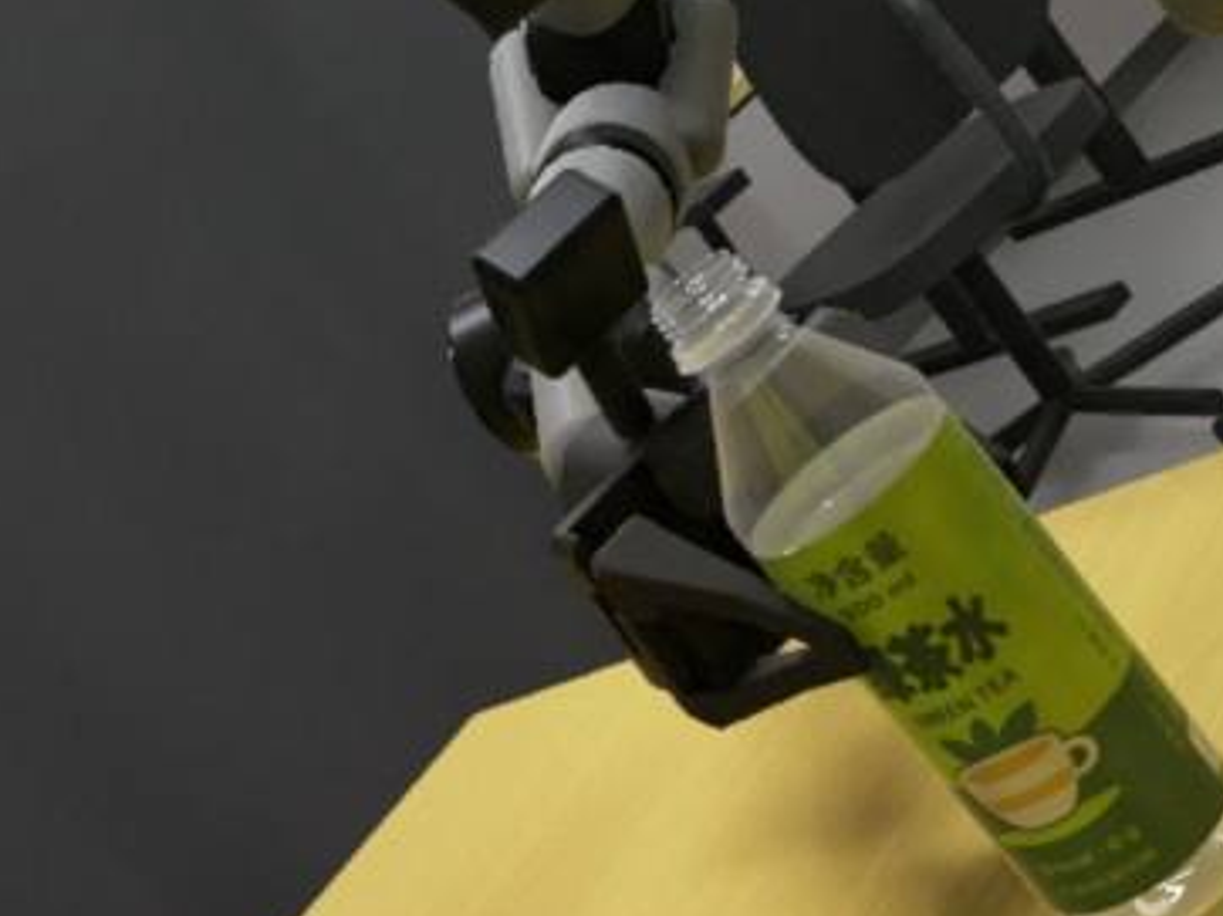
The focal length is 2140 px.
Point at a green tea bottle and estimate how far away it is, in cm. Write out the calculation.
Location: (826, 505)
Endpoints: (681, 277), (1207, 908)
Apparent size = √((1207 - 681)² + (908 - 277)²) = 821 px
True size ≈ 21.6 cm
Depth = focal length · true size / apparent size = 2140 · 21.6 / 821 = 56.3 cm
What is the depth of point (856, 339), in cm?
59.9
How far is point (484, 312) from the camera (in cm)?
75.4
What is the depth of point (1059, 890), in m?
0.573
